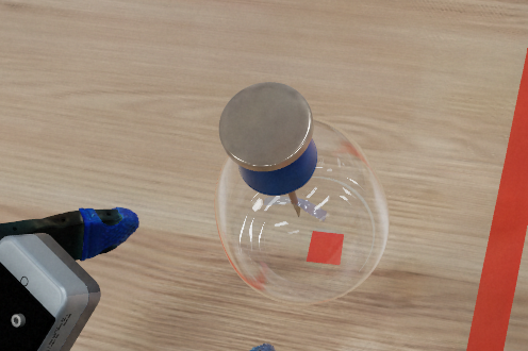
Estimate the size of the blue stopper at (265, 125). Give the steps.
Physical size ≈ 6.0 cm
Endpoints: (246, 87), (297, 189)
Size in the image = √((297 - 246)² + (189 - 87)²) = 114 px
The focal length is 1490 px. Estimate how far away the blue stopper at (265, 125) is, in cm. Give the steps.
Distance from the camera = focal length · physical size / size in the image = 1490 · 6.0 / 114 = 78.4 cm
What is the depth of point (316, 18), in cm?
93.0
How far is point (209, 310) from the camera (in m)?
0.876
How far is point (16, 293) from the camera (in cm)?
58.5
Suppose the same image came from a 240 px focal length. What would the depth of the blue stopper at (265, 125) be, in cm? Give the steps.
Distance from the camera = focal length · physical size / size in the image = 240 · 6.0 / 114 = 12.6 cm
